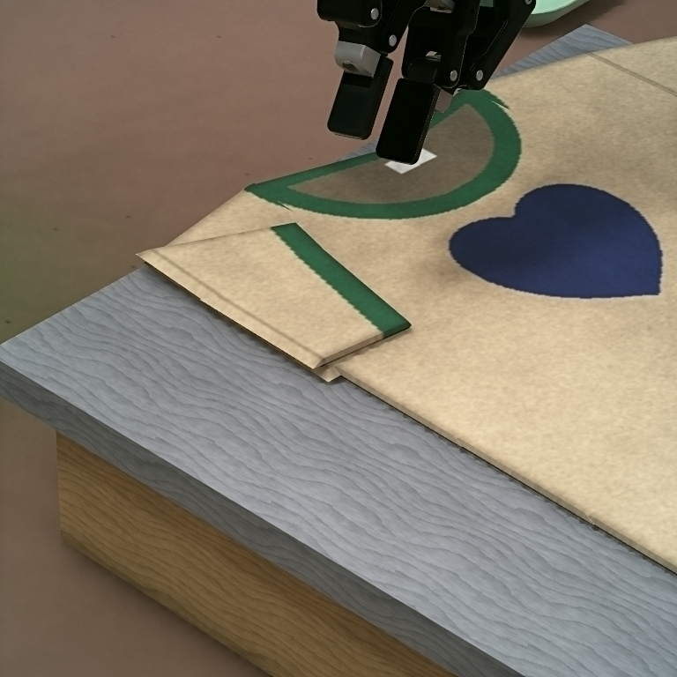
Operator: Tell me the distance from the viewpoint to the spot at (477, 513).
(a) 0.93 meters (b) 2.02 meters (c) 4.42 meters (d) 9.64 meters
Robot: (a) 0.93 meters
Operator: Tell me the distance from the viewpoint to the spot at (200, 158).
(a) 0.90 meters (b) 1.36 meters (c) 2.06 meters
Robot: (b) 1.36 meters
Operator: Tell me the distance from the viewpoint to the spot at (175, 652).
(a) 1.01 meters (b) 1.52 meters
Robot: (a) 1.01 meters
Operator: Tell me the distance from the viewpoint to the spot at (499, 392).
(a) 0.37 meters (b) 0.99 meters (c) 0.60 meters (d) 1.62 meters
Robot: (b) 0.99 meters
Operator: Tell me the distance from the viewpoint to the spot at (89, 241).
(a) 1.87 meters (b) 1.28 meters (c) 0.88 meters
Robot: (b) 1.28 meters
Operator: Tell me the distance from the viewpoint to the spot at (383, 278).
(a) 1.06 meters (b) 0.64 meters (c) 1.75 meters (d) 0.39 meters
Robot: (a) 1.06 meters
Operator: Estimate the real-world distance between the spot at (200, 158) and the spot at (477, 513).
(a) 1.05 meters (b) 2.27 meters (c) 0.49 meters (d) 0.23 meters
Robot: (c) 0.49 meters
